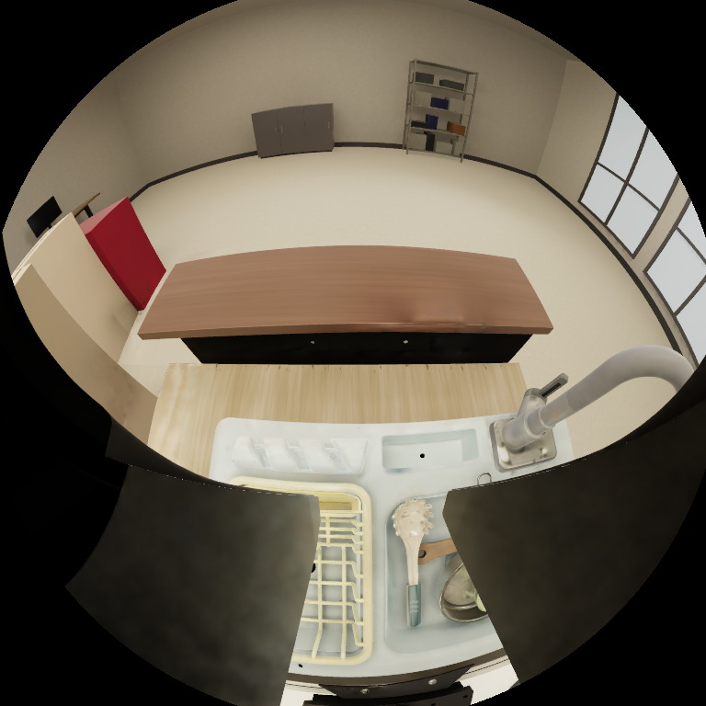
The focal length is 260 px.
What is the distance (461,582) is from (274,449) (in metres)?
0.244

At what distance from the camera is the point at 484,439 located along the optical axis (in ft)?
0.719

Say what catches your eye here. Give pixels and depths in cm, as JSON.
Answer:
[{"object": "yellow dish rack", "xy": [335, 506], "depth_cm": 21.8}, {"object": "white pasta spoon", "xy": [411, 517], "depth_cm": 20.4}, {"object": "grey faucet", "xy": [634, 366], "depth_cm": 7.9}]

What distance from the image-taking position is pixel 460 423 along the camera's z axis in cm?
22.9

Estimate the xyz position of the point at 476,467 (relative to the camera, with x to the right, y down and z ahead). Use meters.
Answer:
(0.116, 0.108, 0.205)

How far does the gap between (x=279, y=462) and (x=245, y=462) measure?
1.35 inches

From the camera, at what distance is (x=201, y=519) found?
16 millimetres

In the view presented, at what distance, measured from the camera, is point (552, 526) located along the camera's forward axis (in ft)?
0.086

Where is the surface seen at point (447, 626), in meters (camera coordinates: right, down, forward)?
(0.098, 0.285, 0.142)

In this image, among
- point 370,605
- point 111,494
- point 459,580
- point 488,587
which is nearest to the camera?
point 111,494

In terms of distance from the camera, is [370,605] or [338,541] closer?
[370,605]

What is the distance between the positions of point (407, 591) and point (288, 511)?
0.252 meters

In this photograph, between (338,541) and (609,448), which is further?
(338,541)

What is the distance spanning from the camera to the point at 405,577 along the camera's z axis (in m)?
0.192

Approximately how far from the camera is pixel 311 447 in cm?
20.1

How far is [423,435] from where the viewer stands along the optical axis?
229mm

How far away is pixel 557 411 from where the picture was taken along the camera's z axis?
14.4 centimetres

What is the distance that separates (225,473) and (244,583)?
22.7cm
